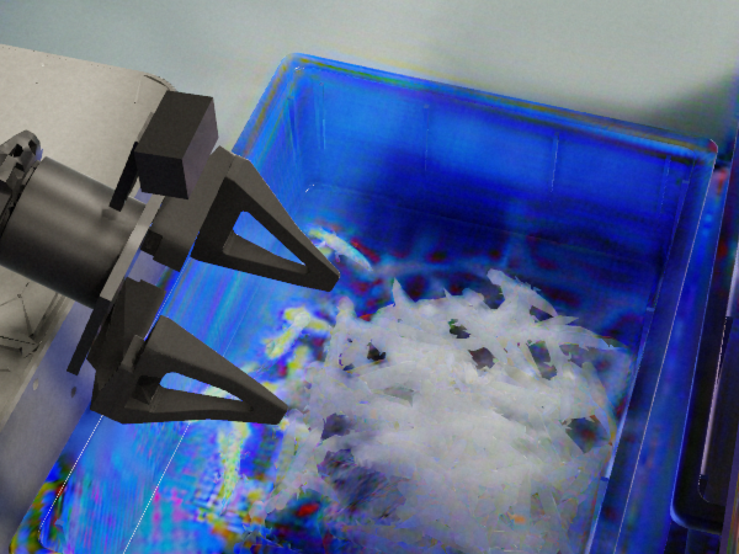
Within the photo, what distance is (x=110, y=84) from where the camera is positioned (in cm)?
135.9

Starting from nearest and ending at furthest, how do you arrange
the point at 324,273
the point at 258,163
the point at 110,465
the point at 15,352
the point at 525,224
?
1. the point at 324,273
2. the point at 15,352
3. the point at 110,465
4. the point at 258,163
5. the point at 525,224

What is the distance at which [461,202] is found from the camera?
1.584 m

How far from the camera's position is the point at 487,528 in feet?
4.229

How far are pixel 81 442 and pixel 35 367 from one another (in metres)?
0.099

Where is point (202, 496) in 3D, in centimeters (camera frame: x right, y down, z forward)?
(-14.2, 18.7, 136.2)

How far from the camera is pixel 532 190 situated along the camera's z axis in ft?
5.073

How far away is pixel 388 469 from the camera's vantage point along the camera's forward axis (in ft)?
4.348

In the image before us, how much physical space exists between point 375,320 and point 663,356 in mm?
303

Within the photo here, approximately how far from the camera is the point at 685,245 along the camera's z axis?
1.367m

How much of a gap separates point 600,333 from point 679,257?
15.7cm

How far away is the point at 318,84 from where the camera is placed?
154.2 cm

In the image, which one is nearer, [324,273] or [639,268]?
[324,273]

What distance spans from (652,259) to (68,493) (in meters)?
0.635

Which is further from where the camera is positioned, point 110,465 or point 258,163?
point 258,163

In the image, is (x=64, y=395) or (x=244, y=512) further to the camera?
(x=244, y=512)

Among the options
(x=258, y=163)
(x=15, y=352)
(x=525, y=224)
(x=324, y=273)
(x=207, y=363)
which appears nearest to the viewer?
(x=207, y=363)

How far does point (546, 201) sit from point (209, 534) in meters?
0.471

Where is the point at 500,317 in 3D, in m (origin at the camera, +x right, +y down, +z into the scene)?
(0.121, 0.037, 1.481)

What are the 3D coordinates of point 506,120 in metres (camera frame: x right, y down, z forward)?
(0.129, -0.147, 1.501)

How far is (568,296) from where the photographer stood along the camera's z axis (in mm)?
1522

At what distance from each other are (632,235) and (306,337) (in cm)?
33.2

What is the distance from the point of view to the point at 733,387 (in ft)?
4.742
